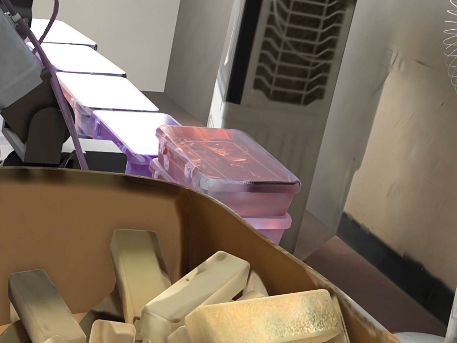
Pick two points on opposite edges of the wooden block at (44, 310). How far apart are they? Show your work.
Real span ≈ 3.5 cm
Endpoints: (22, 324), (62, 299)
Span in pixels = sqrt((62 - 22)^2 + (324 - 299)^2) = 47 px
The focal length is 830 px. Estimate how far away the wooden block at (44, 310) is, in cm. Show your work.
Distance from the camera = focal length * real span / span in pixels = 830 * 3.5 / 47 = 61.8 cm
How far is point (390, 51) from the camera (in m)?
2.770
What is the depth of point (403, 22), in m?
2.711
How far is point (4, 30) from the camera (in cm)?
73.3
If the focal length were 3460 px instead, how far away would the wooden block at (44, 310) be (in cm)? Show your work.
Distance from the camera = focal length * real span / span in pixels = 3460 * 3.5 / 47 = 257.7 cm
